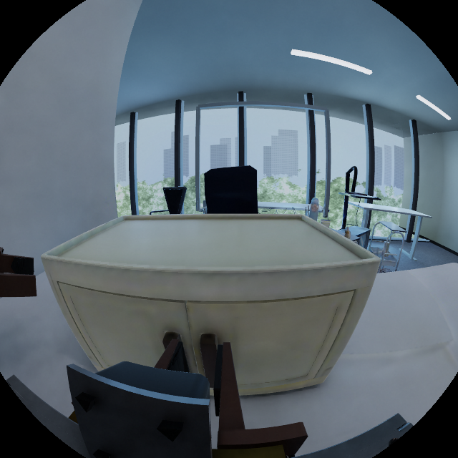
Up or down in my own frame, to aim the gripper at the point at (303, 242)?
up
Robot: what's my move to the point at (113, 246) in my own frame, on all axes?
left: 10.4 centimetres; up: 5.8 centimetres; forward: 7.6 centimetres
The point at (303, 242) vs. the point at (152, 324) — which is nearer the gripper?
the point at (152, 324)
